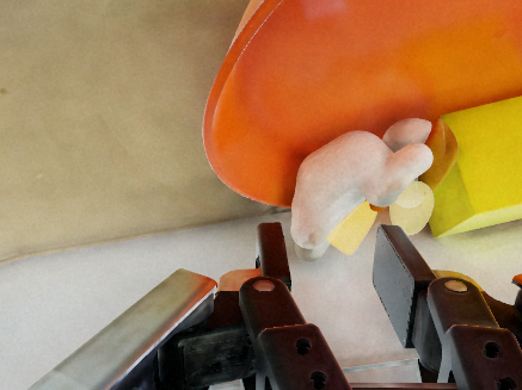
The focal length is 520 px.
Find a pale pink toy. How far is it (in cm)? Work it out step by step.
Pixel: (378, 178)
Opposite edges: (291, 206), (451, 170)
Size in pixels = √((451 - 291)² + (206 - 170)²) = 164 px
Physical size ≈ 5.8 cm
Depth = focal length · physical size / size in pixels = 520 · 5.8 / 164 = 18.4 cm
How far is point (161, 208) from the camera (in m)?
0.23
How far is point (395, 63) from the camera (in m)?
0.16
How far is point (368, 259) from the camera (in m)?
0.20
